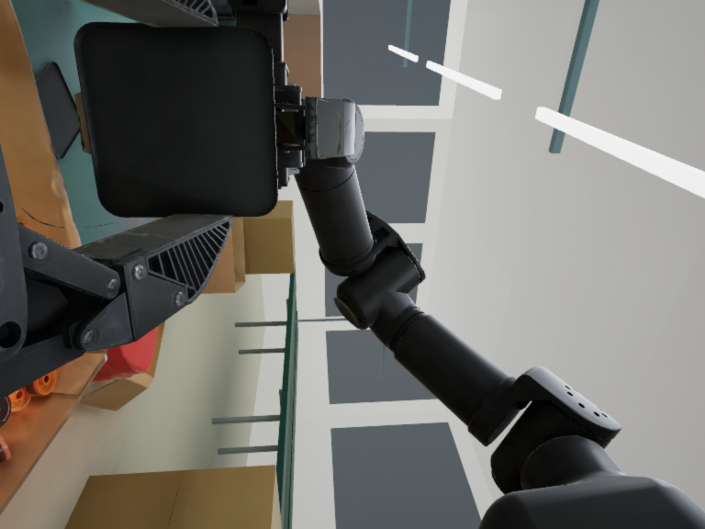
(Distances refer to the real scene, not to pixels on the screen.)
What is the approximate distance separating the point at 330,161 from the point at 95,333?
38.5 centimetres

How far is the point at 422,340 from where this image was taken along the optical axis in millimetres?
599

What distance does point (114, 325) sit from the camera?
0.12m

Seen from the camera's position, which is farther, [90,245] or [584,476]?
[584,476]

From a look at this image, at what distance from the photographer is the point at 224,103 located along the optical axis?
18.0 cm

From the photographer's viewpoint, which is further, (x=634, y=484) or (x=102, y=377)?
(x=102, y=377)

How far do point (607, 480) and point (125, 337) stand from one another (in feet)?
1.46

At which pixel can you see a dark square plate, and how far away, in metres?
(183,133), 0.182 metres

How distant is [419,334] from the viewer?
1.979ft

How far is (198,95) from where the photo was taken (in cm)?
17.8

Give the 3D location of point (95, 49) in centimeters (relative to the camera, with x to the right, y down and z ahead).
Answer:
(-9.9, -8.3, 17.0)

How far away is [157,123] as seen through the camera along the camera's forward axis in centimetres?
18.0

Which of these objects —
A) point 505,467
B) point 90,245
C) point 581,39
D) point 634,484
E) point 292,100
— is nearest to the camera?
point 90,245

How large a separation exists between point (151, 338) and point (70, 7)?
118.9 centimetres

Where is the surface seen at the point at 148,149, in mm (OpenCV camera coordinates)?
(-85, -48, 183)

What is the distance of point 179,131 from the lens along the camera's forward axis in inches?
7.15

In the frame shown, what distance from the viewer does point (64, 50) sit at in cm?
47.4
